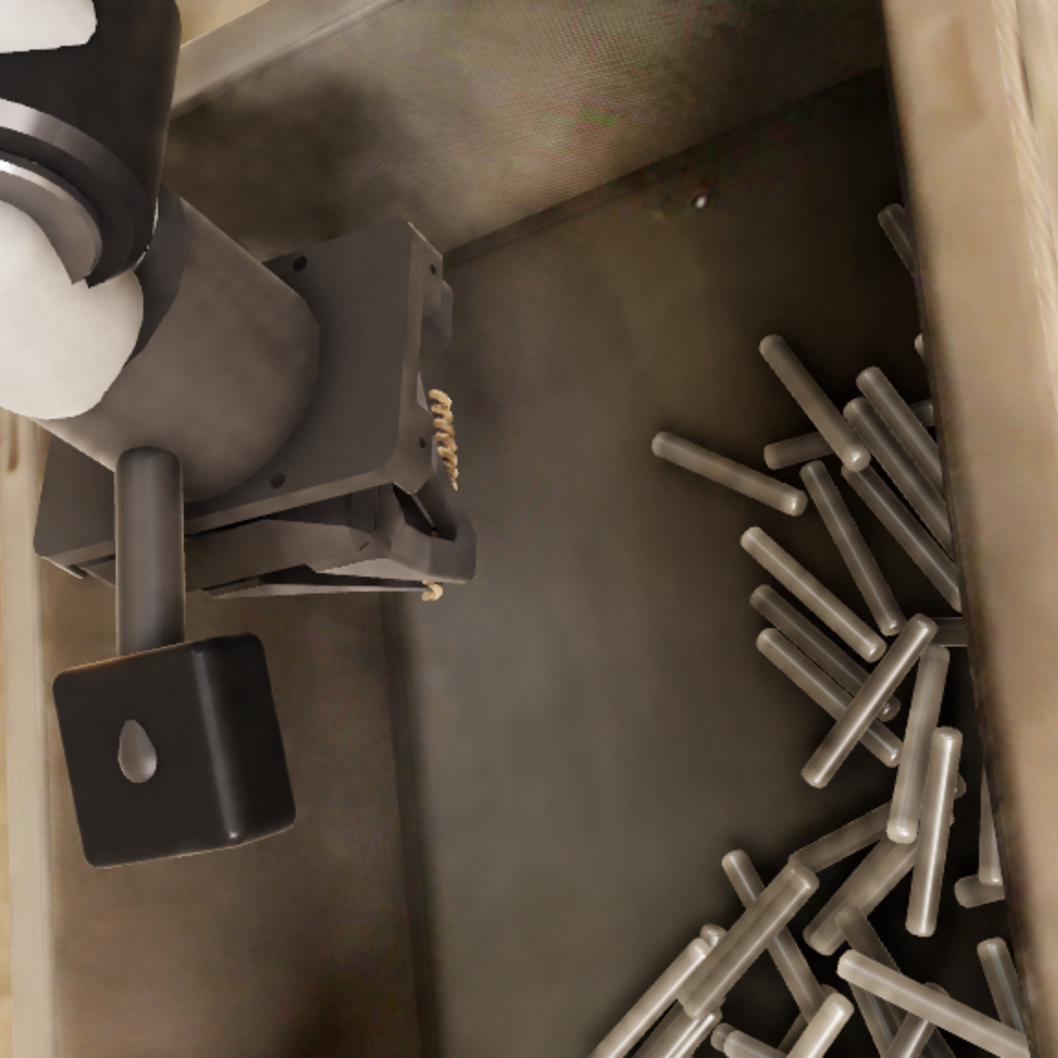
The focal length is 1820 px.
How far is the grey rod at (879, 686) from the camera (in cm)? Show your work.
True size ~ 5.4 cm
Edge pixels: (810, 782), (929, 618)
Size in pixels = sqrt((929 - 810)**2 + (782 - 618)**2) = 203 px
Distance from the camera = focal length * true size / size in pixels = 1820 * 5.4 / 203 = 48.4 cm
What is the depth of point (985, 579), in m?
0.348
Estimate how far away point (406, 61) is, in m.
0.486
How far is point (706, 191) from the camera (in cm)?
54.4
